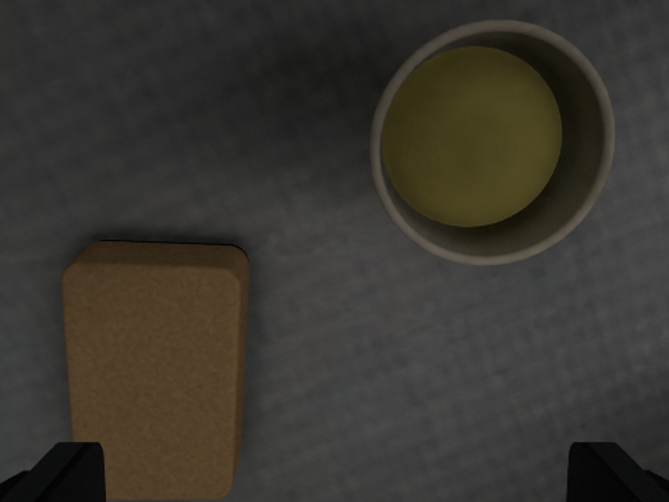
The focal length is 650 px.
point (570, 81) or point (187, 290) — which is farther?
point (187, 290)

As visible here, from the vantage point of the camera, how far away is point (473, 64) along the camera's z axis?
0.199 m

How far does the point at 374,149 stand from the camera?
19.2 cm

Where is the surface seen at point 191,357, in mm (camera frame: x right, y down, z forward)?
(-58, 43, 261)

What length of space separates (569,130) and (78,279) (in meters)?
0.187

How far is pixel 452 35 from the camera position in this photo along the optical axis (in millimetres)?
183

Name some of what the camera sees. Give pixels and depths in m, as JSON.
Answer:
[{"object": "white paper cup", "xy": [537, 46], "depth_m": 0.193}, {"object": "tan rectangular block", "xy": [174, 424], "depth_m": 0.270}]

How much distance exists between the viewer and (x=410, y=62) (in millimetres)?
185

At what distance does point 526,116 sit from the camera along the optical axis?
0.194 meters

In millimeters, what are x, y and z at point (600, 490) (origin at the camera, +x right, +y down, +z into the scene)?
(43, 39, 105)

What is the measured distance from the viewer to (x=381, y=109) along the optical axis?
0.618 feet

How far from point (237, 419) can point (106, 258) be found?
0.087 metres

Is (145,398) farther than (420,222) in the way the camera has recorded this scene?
Yes

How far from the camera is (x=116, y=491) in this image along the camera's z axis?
27.9 centimetres

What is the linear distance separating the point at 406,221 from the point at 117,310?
125 mm

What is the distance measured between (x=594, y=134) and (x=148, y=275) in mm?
166

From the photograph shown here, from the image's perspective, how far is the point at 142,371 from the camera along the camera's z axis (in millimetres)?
263

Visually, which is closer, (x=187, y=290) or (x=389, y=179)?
(x=389, y=179)
